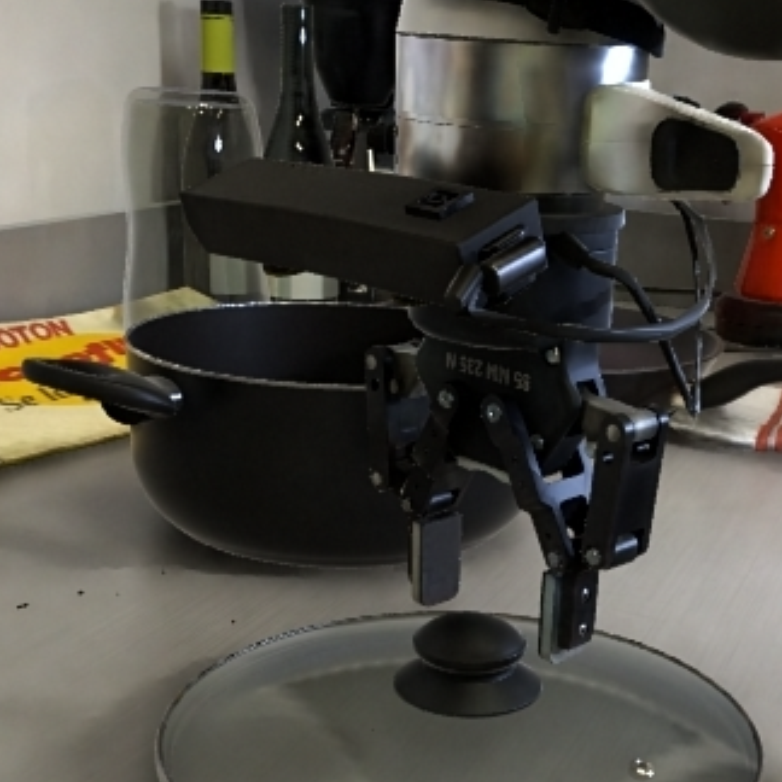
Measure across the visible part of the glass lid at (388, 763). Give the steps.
Real size ~ 23.7 cm
Edges: (157, 763), (762, 763)
Apparent size = 762 - 157 = 605 px
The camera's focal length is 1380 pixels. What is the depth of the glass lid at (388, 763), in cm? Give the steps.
Depth = focal length * real size / apparent size = 1380 * 23.7 / 605 = 54.1 cm
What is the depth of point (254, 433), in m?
0.707
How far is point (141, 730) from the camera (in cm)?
57.6
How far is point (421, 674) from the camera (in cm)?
55.3
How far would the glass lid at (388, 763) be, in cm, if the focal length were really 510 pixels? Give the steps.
Depth = focal length * real size / apparent size = 510 * 23.7 / 605 = 20.0 cm
